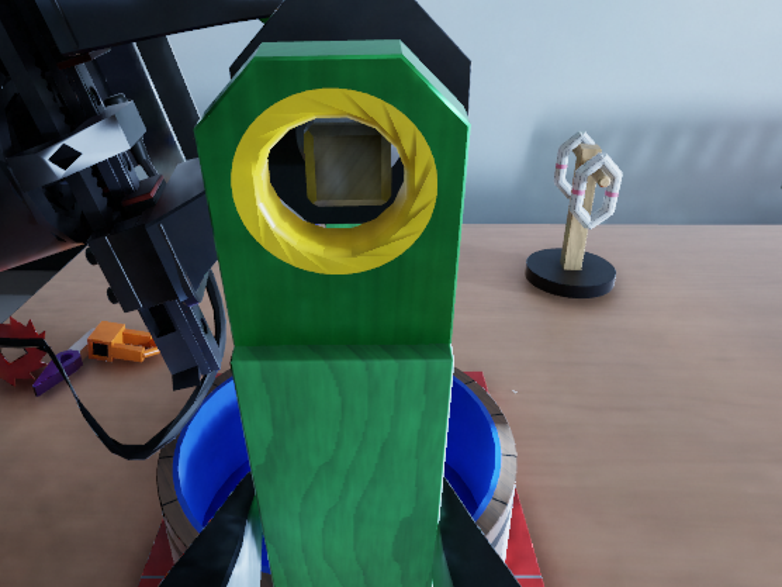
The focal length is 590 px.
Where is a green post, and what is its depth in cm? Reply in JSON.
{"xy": [379, 423], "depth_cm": 8.0}
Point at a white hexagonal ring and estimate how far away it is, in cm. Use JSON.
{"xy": [580, 211], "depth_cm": 36.7}
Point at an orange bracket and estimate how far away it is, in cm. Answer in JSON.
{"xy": [101, 341], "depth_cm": 33.6}
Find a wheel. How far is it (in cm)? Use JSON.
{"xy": [23, 369], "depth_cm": 32.0}
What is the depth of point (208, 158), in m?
0.062
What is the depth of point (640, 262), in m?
0.445
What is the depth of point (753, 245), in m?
0.468
